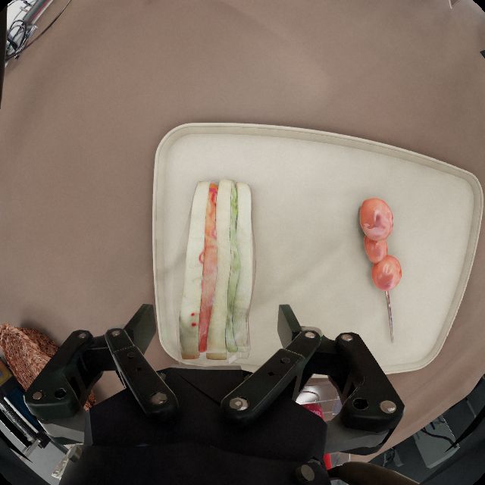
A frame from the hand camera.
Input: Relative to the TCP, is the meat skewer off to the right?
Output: yes
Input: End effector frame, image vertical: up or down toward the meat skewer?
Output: up
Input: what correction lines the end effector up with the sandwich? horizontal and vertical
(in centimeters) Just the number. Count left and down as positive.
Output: -0.2, -4.0
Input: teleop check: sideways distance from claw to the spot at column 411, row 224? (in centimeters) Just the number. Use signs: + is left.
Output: -19.8
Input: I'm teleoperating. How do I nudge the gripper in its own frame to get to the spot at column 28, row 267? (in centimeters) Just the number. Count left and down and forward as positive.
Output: 34.2, 1.5, 13.4
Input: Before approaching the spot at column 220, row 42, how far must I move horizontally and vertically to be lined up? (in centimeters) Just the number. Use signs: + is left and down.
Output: 0.2, -25.4
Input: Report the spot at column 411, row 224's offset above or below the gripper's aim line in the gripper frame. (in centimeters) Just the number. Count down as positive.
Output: -6.0
